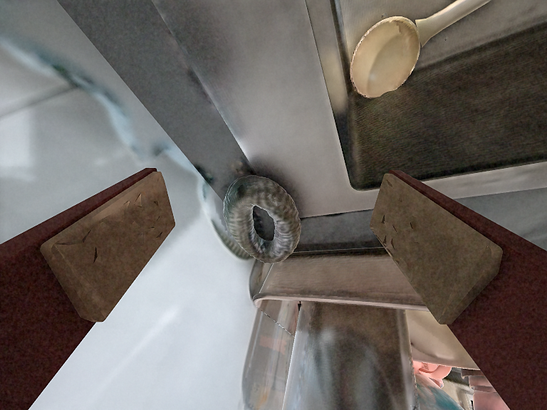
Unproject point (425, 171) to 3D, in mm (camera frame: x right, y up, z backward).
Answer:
(113, 25, -149)

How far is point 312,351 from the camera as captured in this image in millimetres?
191

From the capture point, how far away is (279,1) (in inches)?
3.66

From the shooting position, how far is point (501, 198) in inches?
5.66

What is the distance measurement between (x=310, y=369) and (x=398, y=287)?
10.8 cm

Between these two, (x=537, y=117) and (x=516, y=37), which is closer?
(x=537, y=117)

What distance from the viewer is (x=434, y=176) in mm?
144

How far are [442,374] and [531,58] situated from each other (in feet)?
1.175

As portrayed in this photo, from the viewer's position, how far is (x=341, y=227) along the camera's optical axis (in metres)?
0.203

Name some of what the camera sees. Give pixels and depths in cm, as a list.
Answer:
- plastic rice scoop (395,37): 22.5 cm
- ring scourer (240,198): 16.1 cm

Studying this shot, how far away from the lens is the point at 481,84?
0.618 ft

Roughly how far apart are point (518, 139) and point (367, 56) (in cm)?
17.7

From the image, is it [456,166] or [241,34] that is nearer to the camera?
[241,34]

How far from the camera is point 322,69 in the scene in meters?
0.109

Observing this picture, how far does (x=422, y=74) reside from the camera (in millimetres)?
242

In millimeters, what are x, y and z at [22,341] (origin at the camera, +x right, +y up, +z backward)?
(-40, -22, -32)

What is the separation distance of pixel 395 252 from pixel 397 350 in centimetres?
18.4
